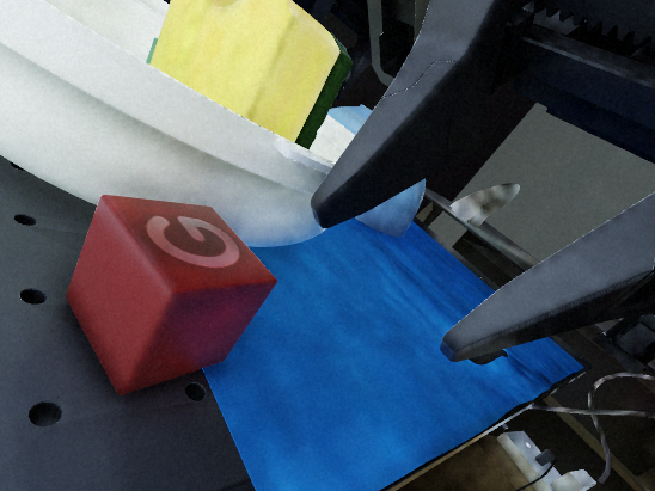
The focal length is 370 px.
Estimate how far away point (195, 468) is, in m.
0.072
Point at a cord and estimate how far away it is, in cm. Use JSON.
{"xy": [642, 413], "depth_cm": 69.0}
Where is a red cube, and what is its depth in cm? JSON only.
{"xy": [150, 272], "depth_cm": 6.5}
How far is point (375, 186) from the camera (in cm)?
10.3
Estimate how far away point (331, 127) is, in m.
0.243
